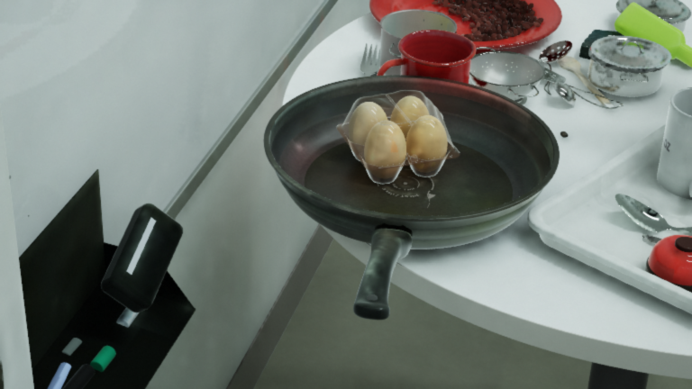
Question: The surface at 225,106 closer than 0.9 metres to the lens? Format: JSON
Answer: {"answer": false}

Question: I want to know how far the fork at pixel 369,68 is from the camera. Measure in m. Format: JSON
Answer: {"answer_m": 1.68}

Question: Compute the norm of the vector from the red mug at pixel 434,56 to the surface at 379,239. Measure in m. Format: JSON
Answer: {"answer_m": 0.45}

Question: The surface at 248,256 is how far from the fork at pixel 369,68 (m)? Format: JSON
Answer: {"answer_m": 0.52}

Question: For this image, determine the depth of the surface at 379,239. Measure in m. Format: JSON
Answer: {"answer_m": 1.23}

